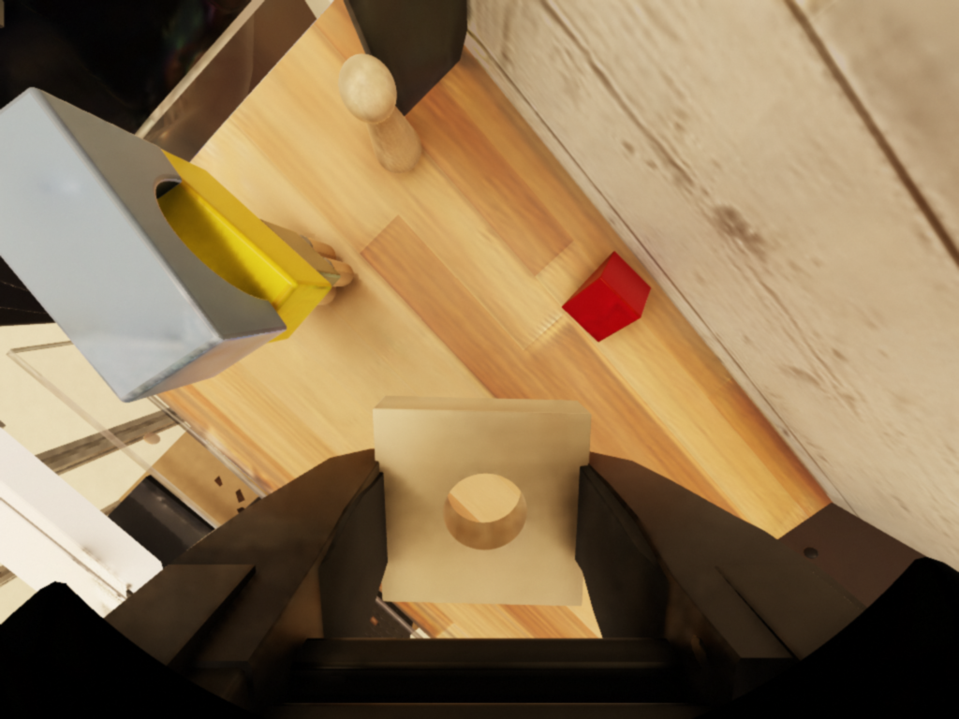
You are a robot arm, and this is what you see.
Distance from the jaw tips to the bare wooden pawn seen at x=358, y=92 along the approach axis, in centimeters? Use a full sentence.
Projected onto the approach axis, the distance from the fingertips to the bare wooden pawn seen at x=358, y=92 comes to 6.3 cm.

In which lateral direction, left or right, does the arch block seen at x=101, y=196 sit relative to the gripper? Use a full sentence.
To bring the tool in line with the arch block seen at x=101, y=196, nudge it left.

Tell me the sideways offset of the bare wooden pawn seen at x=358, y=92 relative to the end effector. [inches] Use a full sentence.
Centering the tool tip on the bare wooden pawn seen at x=358, y=92 calls for a sideways translation of 1.7 in left.

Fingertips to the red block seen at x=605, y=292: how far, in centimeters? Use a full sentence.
The distance separating the red block seen at x=605, y=292 from the fingertips is 13.2 cm.

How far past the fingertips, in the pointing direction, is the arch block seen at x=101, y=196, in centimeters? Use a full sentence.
Projected onto the approach axis, the distance from the fingertips to the arch block seen at x=101, y=196 comes to 0.6 cm.

